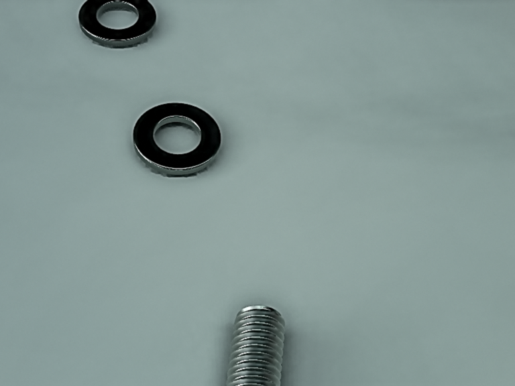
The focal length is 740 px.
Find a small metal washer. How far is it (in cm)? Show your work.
Location: (163, 164)
Edge pixels: (132, 138), (221, 138)
Apparent size = 221 - 132 = 89 px
Physical size: about 2.0 cm
Depth = focal length * physical size / apparent size = 740 * 2.0 / 89 = 16.6 cm
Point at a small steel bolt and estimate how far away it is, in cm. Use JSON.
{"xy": [262, 325], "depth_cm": 13.0}
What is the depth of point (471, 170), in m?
0.169
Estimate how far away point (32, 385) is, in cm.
13.0
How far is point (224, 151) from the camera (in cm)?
16.6
